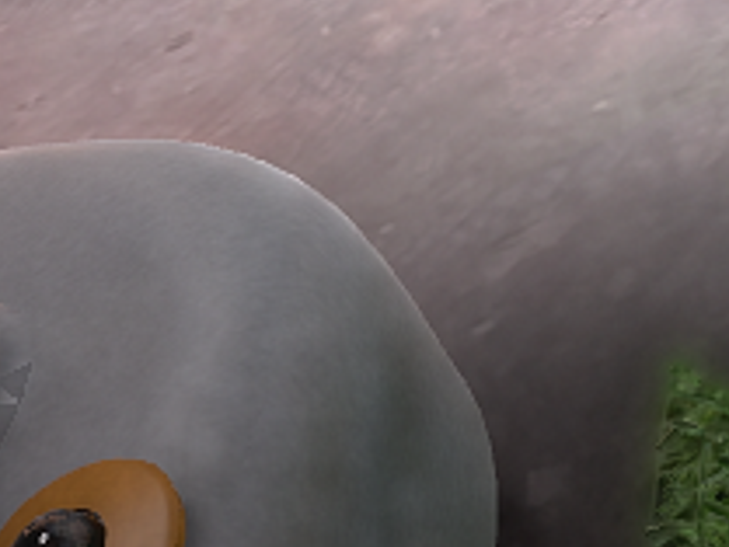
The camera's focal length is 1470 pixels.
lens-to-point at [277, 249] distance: 70 cm
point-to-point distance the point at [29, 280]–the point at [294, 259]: 14 cm
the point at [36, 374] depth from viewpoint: 70 cm
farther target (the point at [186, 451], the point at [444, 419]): the point at [444, 419]
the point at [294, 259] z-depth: 70 cm
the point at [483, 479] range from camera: 77 cm
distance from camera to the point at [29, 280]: 75 cm
